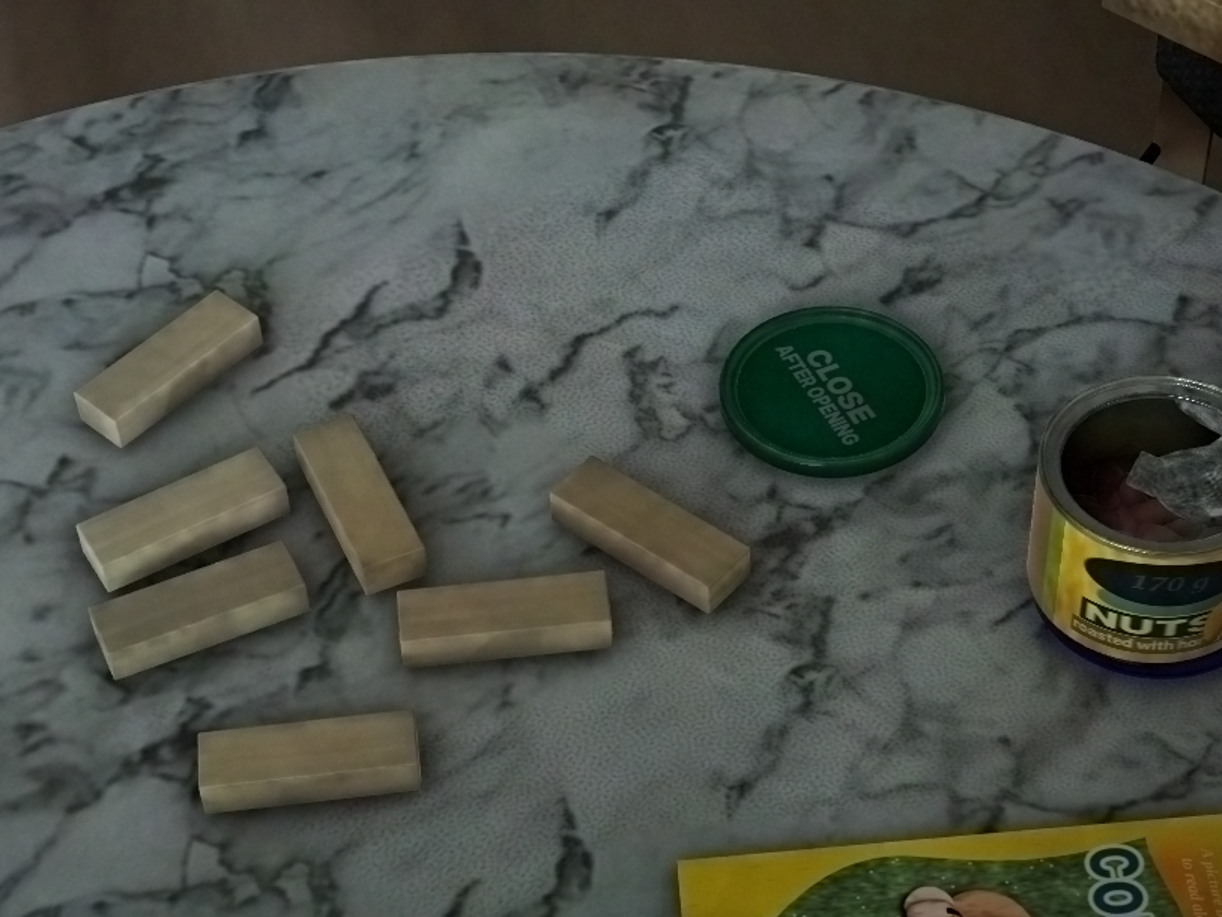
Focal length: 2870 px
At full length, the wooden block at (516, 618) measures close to 3.0 inches.
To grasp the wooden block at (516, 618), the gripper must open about 1.1 inches.
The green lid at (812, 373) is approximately 3.4 inches in width.
